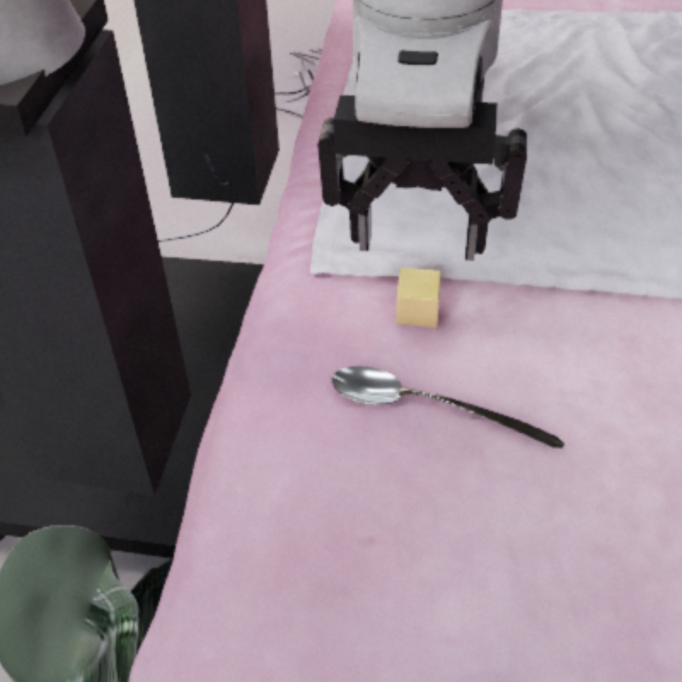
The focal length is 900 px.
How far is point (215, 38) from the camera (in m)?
1.182
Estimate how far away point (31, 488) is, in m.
1.262
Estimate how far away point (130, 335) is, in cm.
87.5
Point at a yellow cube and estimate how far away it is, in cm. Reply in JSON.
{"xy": [410, 306], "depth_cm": 68.4}
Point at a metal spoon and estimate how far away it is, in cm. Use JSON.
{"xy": [369, 391], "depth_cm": 65.3}
